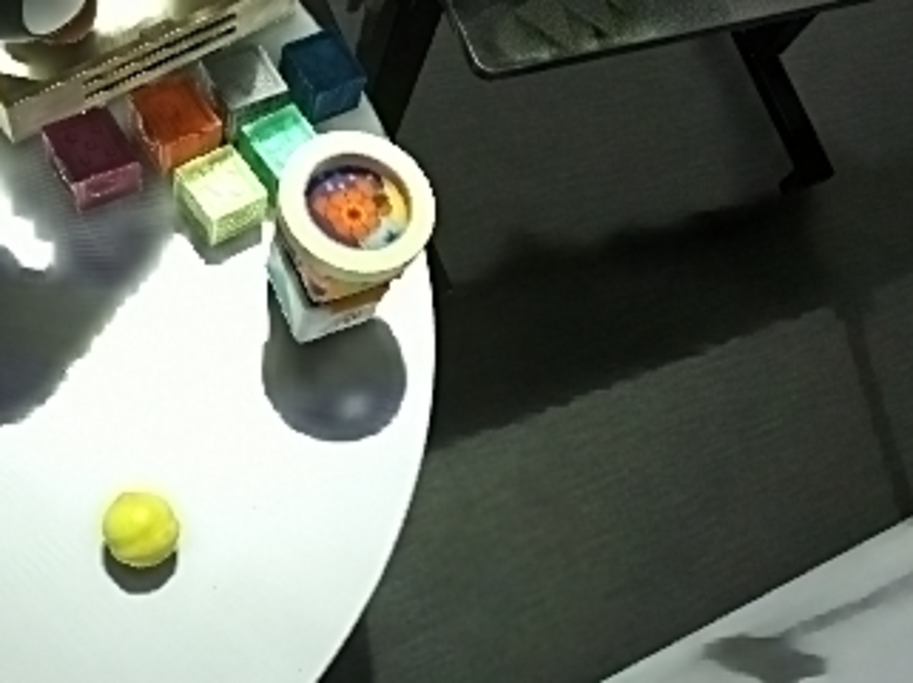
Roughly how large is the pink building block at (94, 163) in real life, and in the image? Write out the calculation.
Real span ≈ 7.3 cm
Edges: (76, 113), (109, 201)
Span in the image = √((109 − 76)² + (201 − 113)²) = 94 px
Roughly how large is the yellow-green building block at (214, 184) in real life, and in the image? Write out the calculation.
Real span ≈ 6.8 cm
Edges: (200, 157), (238, 232)
Span in the image = √((238 − 200)² + (232 − 157)²) = 84 px
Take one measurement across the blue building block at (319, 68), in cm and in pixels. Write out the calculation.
Real span ≈ 7.0 cm
Edges: (306, 37), (339, 113)
Span in the image = √((339 − 306)² + (113 − 37)²) = 83 px
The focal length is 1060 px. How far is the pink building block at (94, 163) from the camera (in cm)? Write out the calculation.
Depth = focal length × real span ÷ span in the image = 1060 × 7.3 ÷ 94 = 82.3 cm
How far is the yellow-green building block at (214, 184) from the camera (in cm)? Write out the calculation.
Depth = focal length × real span ÷ span in the image = 1060 × 6.8 ÷ 84 = 85.8 cm
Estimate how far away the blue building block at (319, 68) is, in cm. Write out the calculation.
Depth = focal length × real span ÷ span in the image = 1060 × 7.0 ÷ 83 = 89.4 cm
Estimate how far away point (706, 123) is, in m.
2.084
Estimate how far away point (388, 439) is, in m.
0.914
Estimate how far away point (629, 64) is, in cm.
205.4
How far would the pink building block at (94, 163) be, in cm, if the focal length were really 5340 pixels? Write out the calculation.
Depth = focal length × real span ÷ span in the image = 5340 × 7.3 ÷ 94 = 414.7 cm
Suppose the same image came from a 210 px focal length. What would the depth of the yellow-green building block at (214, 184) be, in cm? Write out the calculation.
Depth = focal length × real span ÷ span in the image = 210 × 6.8 ÷ 84 = 17.0 cm
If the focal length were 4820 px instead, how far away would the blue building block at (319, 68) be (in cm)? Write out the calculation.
Depth = focal length × real span ÷ span in the image = 4820 × 7.0 ÷ 83 = 406.5 cm
